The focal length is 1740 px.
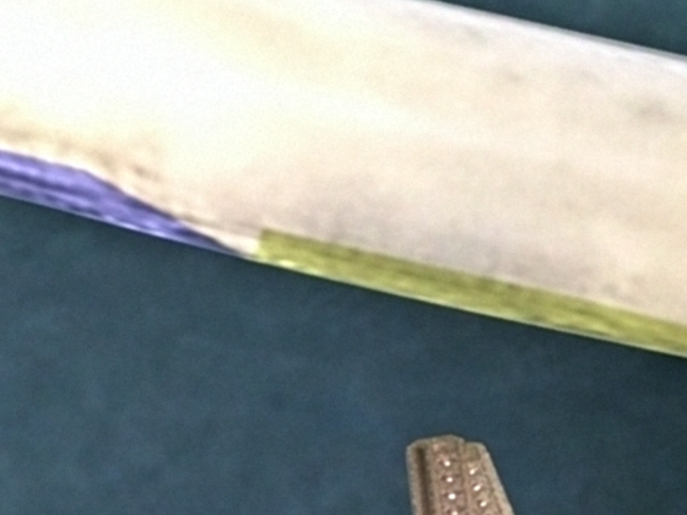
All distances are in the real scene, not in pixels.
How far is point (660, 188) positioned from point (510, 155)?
18mm

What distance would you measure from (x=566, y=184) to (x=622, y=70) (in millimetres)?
17

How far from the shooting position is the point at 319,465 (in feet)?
0.80

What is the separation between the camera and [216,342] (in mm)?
244

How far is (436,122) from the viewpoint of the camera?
20.4 centimetres

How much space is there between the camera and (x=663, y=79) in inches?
8.26

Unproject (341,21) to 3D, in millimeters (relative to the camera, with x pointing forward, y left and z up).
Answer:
(208, 0, 28)

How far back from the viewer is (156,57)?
20.4 cm

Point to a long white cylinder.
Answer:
[429, 123]

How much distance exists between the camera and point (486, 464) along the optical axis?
0.619 feet

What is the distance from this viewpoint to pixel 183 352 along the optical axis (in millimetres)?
244

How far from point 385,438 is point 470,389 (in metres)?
0.01

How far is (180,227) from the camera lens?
0.21m

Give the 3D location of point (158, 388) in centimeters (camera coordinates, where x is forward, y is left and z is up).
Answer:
(24.4, 2.6, -1.8)
